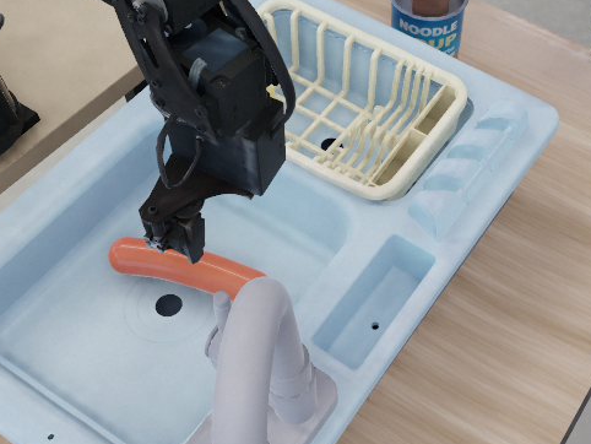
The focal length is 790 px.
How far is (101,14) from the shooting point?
2.707 ft

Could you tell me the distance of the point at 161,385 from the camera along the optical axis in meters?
0.527

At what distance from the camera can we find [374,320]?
1.711 feet

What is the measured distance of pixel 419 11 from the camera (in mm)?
649

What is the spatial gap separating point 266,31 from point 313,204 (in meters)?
0.242

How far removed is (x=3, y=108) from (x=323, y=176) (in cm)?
30.9

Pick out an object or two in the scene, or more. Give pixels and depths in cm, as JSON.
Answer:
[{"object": "grey toy faucet spout", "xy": [248, 366], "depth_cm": 29.2}, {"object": "yellow dish rack", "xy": [394, 185], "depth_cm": 52.7}]

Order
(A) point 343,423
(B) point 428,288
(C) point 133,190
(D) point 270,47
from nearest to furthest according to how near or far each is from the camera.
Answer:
(D) point 270,47
(A) point 343,423
(B) point 428,288
(C) point 133,190

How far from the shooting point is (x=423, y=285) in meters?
0.491

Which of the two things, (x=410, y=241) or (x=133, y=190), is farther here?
(x=133, y=190)

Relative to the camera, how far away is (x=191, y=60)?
34.4cm

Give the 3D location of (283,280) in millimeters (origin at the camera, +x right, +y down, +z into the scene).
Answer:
(-7, 41, 565)

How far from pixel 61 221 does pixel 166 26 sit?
0.855 ft

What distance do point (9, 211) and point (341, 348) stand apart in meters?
0.233

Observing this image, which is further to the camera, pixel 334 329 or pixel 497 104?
pixel 497 104

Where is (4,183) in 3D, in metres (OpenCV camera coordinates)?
(-0.246, -0.032, 0.726)

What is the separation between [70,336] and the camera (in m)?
0.553

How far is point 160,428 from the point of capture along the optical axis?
51.0 centimetres
